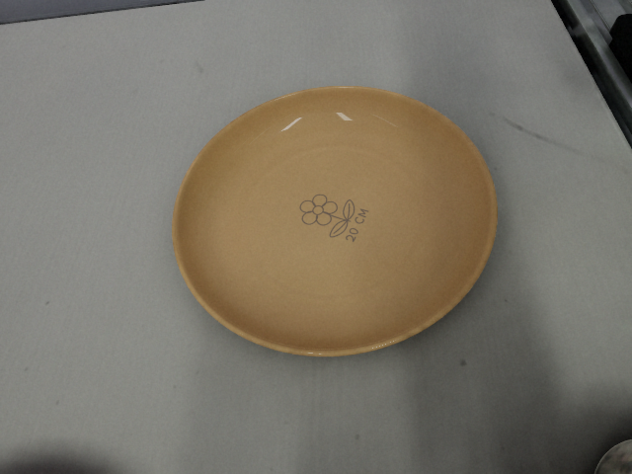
The estimated depth of the yellow-orange plate at pixel x=382, y=226 from the camera is 24.9 centimetres.
In this image, the depth of the spot at pixel x=557, y=297 is roughly 21.8 centimetres.
Measured from the camera, the spot at pixel x=296, y=143 is 29.4 centimetres away.
